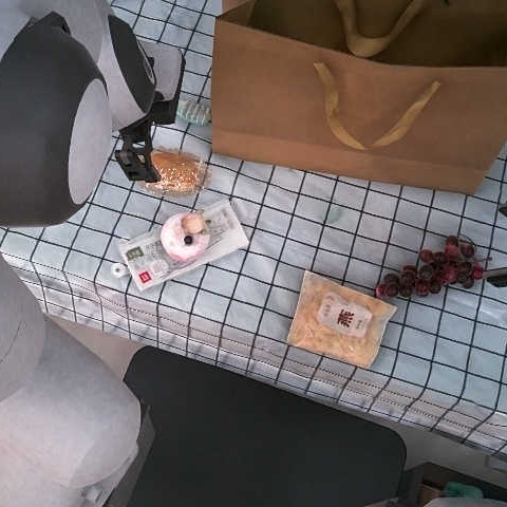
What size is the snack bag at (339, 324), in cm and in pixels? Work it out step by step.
Physical size ≈ 12.3 cm
Opposite edges: (296, 307), (381, 341)
Size in the image = √((381 − 296)² + (341 − 307)²) = 92 px
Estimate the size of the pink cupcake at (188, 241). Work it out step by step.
Physical size ≈ 7.0 cm
Opposite edges: (183, 212), (192, 260)
Size in the image = √((192 − 183)² + (260 − 212)²) = 49 px
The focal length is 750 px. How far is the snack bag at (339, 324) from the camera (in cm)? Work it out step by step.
Distance = focal length × physical size / size in the image = 750 × 12.3 / 92 = 100.3 cm
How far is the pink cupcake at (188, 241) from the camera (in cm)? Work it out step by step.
Distance = focal length × physical size / size in the image = 750 × 7.0 / 49 = 107.1 cm
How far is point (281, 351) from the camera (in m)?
1.062
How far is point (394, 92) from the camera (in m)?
0.946
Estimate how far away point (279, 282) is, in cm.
107.1
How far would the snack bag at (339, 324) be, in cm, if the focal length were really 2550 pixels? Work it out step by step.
Distance = focal length × physical size / size in the image = 2550 × 12.3 / 92 = 340.9 cm
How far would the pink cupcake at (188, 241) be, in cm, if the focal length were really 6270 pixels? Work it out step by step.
Distance = focal length × physical size / size in the image = 6270 × 7.0 / 49 = 895.7 cm
